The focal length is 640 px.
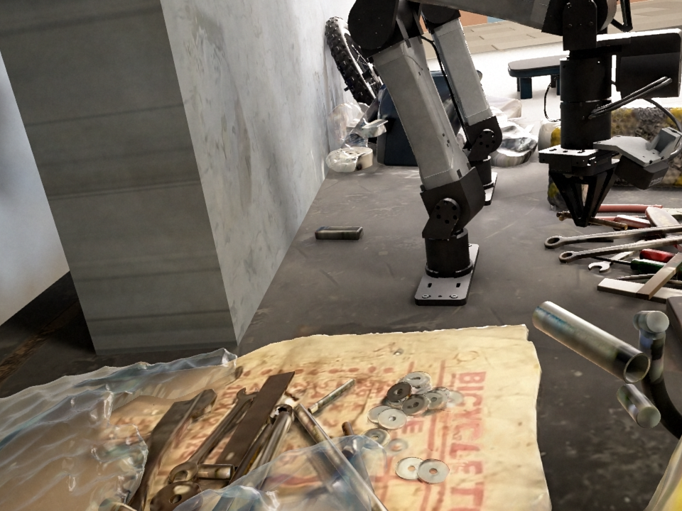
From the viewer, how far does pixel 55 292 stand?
1.103 meters

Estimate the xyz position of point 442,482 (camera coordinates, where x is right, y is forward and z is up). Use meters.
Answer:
(0.085, 0.536, -0.191)

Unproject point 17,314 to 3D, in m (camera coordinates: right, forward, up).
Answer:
(-0.529, 1.037, -0.096)

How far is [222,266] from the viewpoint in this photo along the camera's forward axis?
79.9 cm

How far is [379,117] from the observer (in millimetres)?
1581

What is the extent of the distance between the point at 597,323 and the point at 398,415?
0.959ft

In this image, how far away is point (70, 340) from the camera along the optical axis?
3.008ft

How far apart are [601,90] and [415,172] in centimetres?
79.7

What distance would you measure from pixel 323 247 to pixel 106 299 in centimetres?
41.5

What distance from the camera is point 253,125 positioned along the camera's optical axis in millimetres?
989

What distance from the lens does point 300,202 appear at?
128.5 centimetres

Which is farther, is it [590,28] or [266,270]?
[266,270]

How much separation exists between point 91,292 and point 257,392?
0.930ft

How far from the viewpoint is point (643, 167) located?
69.8 centimetres

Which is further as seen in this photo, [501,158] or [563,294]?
[501,158]

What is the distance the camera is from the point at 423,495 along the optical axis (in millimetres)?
527

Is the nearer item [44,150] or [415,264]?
[44,150]
